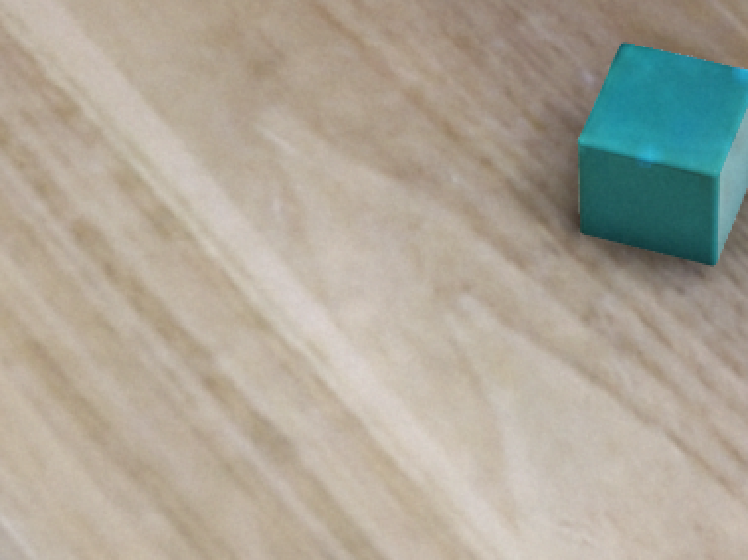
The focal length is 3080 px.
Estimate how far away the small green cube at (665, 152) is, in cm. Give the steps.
Real size ≈ 3.5 cm
Opposite edges: (643, 248), (689, 57)
Size in the image = √((689 - 643)² + (248 - 57)²) = 196 px
Distance = focal length × real size / size in the image = 3080 × 3.5 / 196 = 55.0 cm
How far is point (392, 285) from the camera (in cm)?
55.0
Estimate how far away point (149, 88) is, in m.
0.585
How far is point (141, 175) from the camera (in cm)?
57.0
